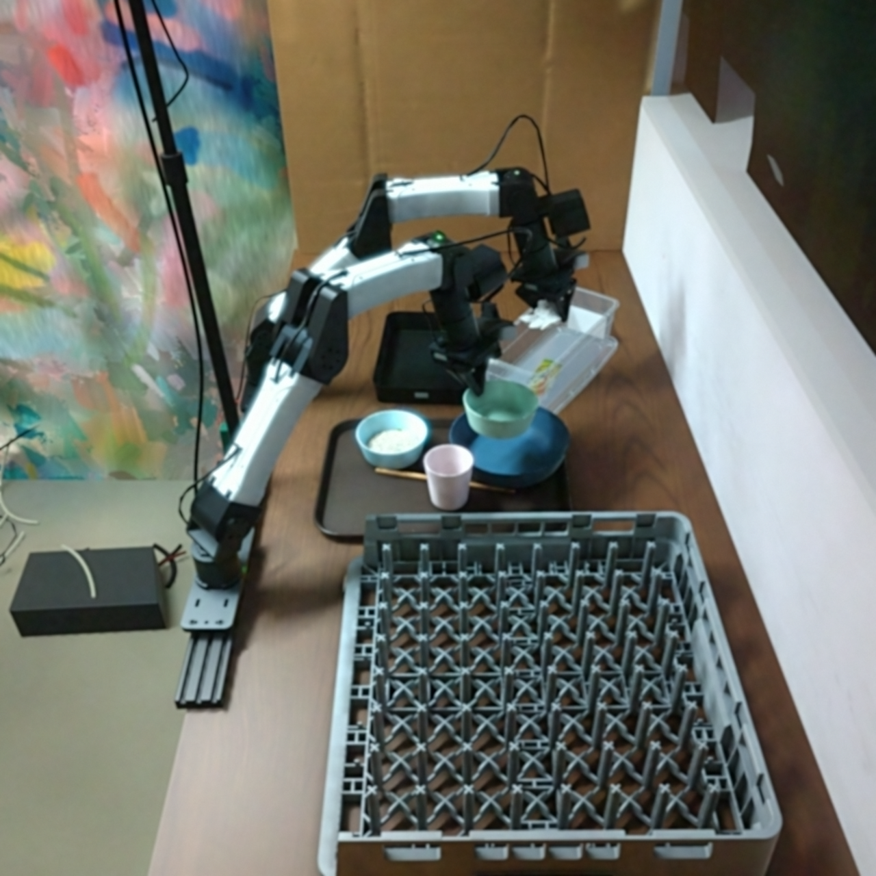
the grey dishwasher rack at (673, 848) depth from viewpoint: 0.97 m.
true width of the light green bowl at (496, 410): 0.12 m.
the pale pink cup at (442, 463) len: 0.10 m.
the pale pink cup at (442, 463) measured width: 0.07 m.
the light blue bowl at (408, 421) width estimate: 0.11 m.
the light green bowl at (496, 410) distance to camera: 1.52 m.
